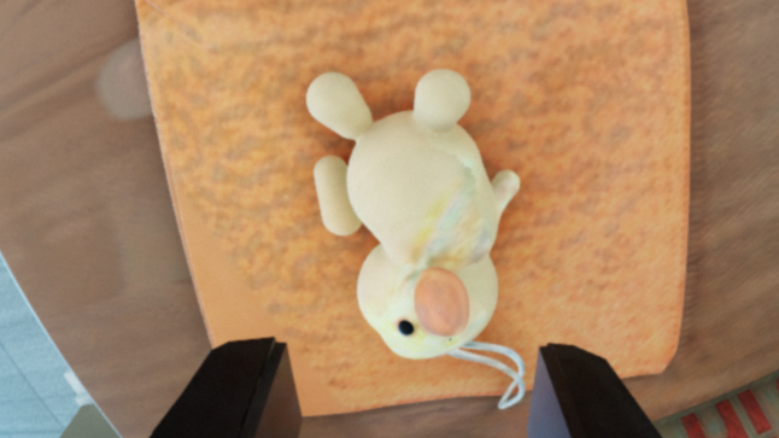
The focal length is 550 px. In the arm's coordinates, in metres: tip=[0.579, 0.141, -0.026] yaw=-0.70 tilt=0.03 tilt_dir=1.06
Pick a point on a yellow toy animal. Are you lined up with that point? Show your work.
Yellow toy animal: at (416, 308)
Going straight down, the gripper lands at: (416, 334)
Error right in the image ≈ 0.000 m
Error up in the image ≈ 0.008 m
Image right, in the arm's axes = (cos(yaw), sin(yaw)) = (cos(-0.70), sin(-0.70)) = (0.765, -0.644)
Image up, in the arm's axes = (-sin(yaw), cos(yaw)) = (0.644, 0.765)
Move = error right × image right + error up × image up = 0.000 × (0.765, -0.644) + 0.008 × (0.644, 0.765) = (0.005, 0.006) m
Goal = tip + move = (0.579, 0.141) + (0.005, 0.006) = (0.584, 0.147) m
Distance to move = √(0.005² + 0.006²) = 0.008 m
Lined up (within 0.02 m)? 0.008 < 0.02, so yes
